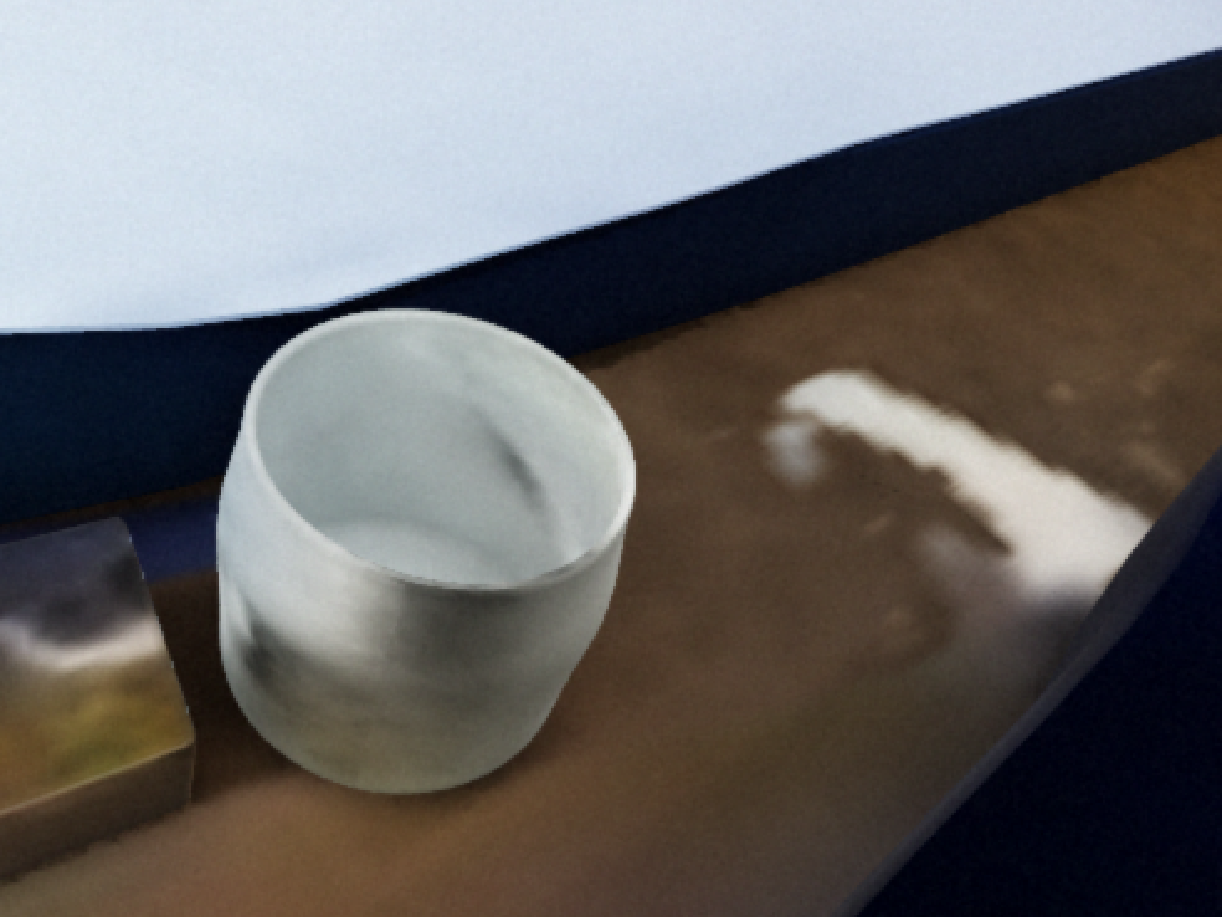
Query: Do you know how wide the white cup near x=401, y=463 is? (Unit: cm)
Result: 7.1 cm
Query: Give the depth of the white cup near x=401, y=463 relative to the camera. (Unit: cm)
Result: 27.7 cm
